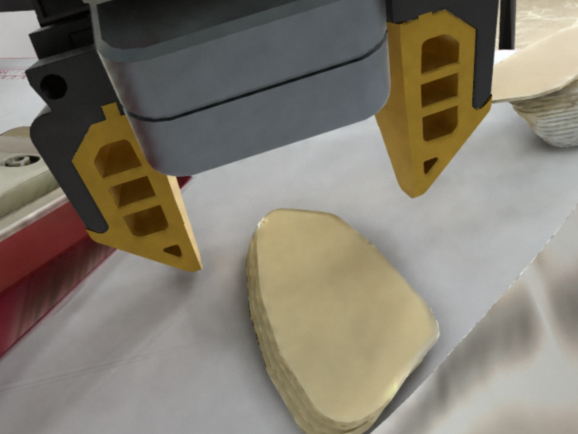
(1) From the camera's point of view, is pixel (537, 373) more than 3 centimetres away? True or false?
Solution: true
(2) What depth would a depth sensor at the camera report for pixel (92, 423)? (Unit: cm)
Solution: 15.6 centimetres
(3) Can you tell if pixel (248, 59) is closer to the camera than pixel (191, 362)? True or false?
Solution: true
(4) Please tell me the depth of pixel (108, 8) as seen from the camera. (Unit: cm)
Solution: 9.3 centimetres
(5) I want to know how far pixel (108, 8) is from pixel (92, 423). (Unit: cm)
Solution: 10.4 centimetres
